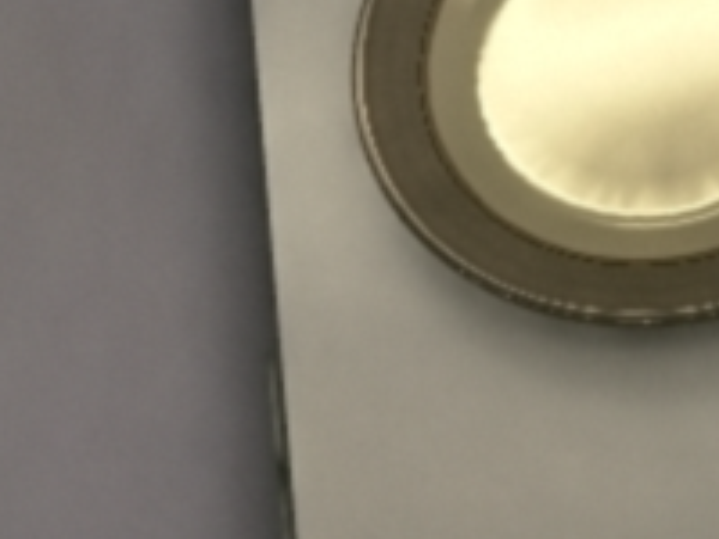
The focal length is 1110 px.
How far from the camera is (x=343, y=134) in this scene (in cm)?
46.7

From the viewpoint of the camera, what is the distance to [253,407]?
1.461 ft

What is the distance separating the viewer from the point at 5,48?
345mm

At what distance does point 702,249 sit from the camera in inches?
15.11

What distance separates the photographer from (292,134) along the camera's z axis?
47.5 centimetres

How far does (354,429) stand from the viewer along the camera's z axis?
42.5 centimetres

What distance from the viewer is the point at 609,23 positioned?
0.43 m

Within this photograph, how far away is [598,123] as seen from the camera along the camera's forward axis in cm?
42.2

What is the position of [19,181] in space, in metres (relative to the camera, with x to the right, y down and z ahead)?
(-0.102, -0.026, 0.335)

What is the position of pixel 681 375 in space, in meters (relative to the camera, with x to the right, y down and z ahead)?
(0.114, 0.038, 0.391)

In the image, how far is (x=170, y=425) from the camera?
38.2cm
